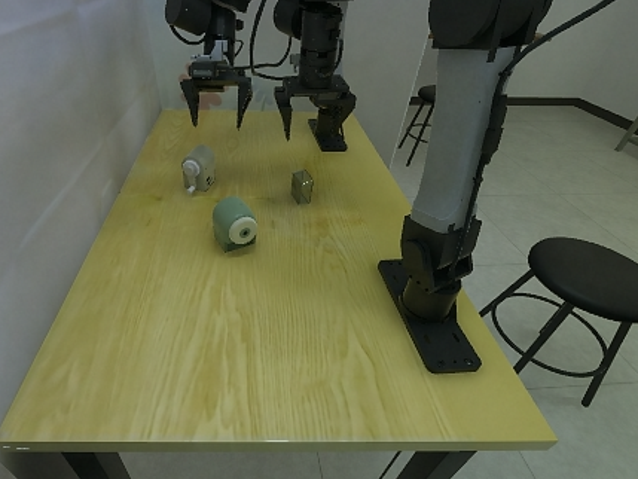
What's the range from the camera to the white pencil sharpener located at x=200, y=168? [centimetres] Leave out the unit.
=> 70.1
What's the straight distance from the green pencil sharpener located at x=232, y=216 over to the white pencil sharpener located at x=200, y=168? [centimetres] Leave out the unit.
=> 20.0
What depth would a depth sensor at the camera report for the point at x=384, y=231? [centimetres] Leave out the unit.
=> 71.3
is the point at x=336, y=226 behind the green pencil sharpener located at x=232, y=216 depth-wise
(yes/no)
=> Yes.
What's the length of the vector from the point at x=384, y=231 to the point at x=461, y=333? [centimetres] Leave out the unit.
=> 23.9
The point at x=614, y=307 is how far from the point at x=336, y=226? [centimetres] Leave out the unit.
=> 82.5
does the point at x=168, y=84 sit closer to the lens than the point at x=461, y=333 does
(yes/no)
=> No.
